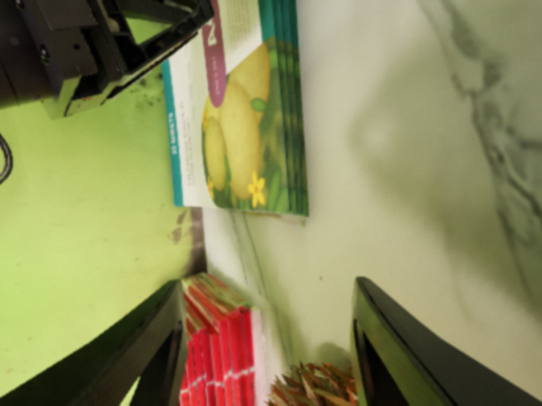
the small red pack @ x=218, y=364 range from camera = 346 millimetres
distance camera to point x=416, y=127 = 156 millimetres
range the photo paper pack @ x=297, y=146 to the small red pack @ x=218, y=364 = 247 millimetres
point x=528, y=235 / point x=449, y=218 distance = 31 millimetres
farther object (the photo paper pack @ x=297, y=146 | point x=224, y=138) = Point x=224, y=138
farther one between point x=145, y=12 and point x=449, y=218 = Point x=145, y=12
